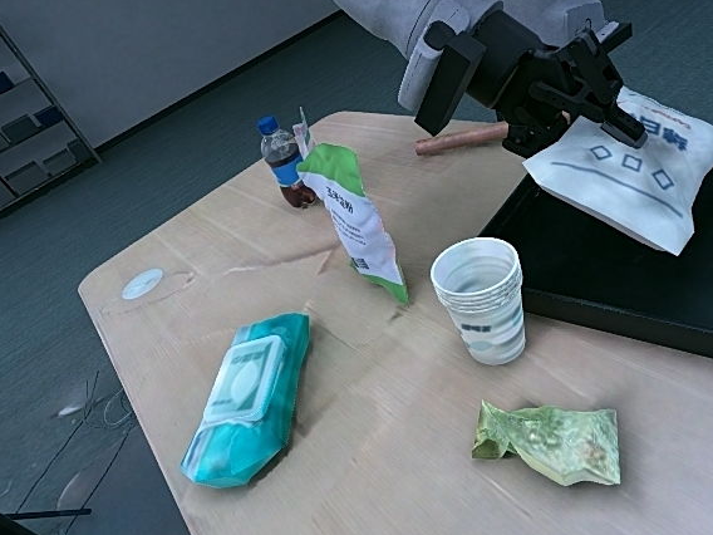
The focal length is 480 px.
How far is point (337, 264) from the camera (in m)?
0.668
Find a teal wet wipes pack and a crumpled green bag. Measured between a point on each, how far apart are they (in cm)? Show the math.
Teal wet wipes pack: at (250, 427), depth ~ 43.8 cm
Crumpled green bag: at (575, 443), depth ~ 32.5 cm
Difference across the image ~ 24.5 cm
Depth difference = 43.8 - 32.5 = 11.3 cm
Total distance = sqrt(difference across the image**2 + depth difference**2) = sqrt(24.5**2 + 11.3**2) = 27.0 cm
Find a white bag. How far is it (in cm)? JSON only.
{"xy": [628, 197], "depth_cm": 39.0}
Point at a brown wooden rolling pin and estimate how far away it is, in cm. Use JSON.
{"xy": [501, 129], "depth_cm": 75.3}
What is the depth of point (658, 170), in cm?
40.5
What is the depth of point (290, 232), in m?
0.787
